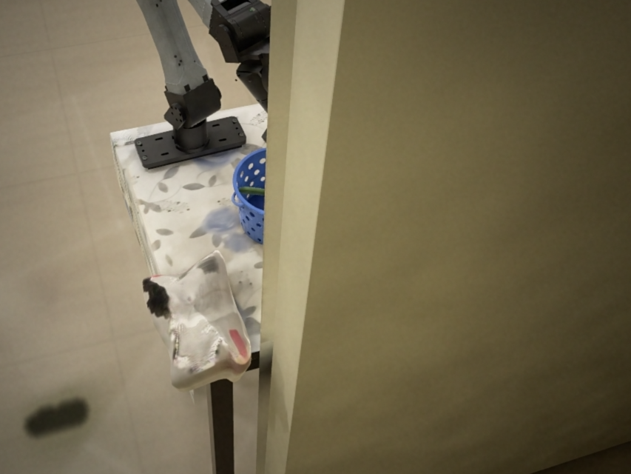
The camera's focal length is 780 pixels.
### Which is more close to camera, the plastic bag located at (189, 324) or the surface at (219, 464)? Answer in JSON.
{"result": "plastic bag located at (189, 324)"}

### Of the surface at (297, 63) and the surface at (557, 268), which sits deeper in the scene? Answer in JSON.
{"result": "surface at (557, 268)"}

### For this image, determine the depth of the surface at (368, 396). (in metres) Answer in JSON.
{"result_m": 1.181}

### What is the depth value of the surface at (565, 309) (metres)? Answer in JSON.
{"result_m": 1.171}

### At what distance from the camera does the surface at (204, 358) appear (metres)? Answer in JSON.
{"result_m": 1.109}

